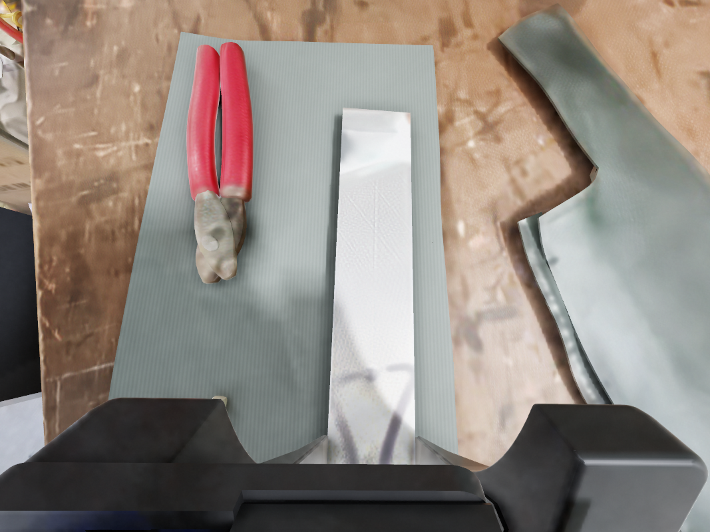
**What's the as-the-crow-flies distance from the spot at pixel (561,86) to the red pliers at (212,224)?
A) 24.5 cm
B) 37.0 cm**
A

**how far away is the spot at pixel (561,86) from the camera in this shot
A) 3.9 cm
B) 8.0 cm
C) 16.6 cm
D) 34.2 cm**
C

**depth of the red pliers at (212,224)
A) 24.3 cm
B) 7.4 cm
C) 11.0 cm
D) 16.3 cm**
D

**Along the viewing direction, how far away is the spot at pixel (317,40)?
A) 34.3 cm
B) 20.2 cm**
B

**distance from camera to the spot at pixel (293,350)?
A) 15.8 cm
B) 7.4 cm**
A

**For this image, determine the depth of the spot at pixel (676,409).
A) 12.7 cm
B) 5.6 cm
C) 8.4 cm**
A

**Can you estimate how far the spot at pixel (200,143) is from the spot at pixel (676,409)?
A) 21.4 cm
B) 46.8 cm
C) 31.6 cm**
C

